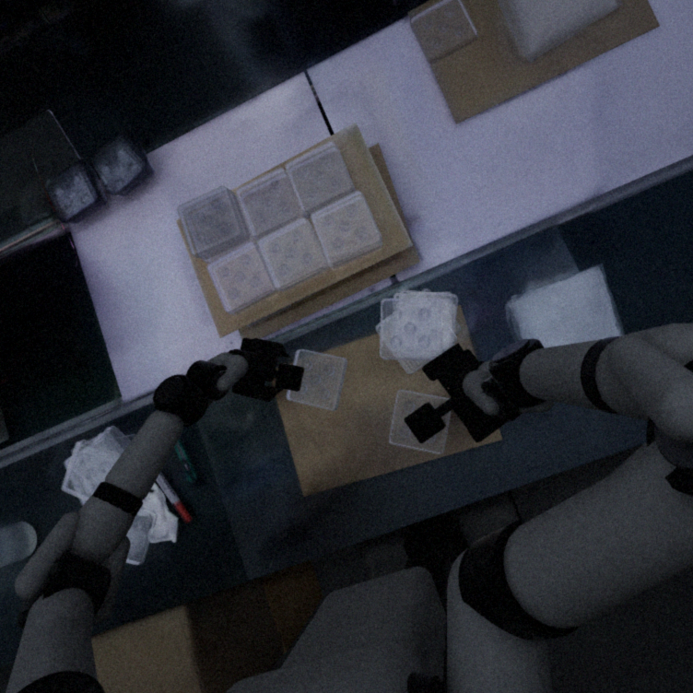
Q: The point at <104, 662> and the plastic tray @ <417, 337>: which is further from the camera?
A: The point at <104, 662>
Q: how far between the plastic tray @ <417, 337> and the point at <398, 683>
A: 51.9 centimetres
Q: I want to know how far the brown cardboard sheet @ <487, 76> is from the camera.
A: 95.3 centimetres
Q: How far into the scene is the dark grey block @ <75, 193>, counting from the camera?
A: 109.1 centimetres
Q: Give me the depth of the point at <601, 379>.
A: 38.5 centimetres
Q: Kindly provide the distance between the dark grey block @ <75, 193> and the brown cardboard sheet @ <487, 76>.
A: 88.4 centimetres
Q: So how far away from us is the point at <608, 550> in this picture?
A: 31.9 centimetres
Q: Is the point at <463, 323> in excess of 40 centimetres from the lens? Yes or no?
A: Yes
